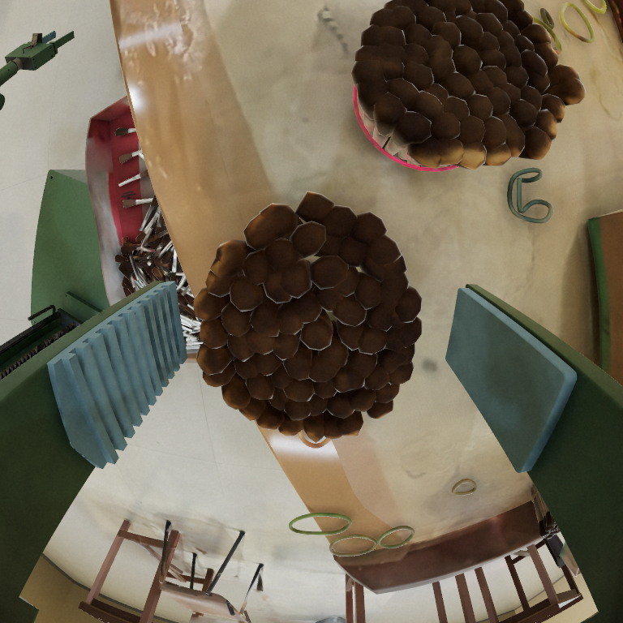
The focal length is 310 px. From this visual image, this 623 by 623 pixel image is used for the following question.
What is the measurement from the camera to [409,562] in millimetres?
195

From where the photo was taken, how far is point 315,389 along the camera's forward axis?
82 mm

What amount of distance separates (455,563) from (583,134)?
318mm

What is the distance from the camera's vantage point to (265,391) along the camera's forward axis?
0.080 m

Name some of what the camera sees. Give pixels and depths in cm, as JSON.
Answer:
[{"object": "green rubber band", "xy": [513, 177], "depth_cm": 10.7}]

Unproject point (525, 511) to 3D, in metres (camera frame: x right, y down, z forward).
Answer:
(0.196, 0.184, 0.191)

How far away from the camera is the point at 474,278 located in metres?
0.127

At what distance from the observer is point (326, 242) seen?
0.224 feet

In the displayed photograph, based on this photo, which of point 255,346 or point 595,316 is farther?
point 595,316

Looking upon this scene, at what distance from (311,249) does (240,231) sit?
67 millimetres

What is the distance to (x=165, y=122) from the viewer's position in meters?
0.106

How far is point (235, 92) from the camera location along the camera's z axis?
0.102m

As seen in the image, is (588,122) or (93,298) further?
(93,298)

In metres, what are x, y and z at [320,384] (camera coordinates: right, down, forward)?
(0.002, 0.020, 0.080)

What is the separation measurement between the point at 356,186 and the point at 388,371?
0.249 feet

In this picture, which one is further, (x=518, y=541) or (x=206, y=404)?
(x=206, y=404)

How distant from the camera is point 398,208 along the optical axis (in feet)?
0.387

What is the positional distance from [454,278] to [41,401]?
5.72 inches
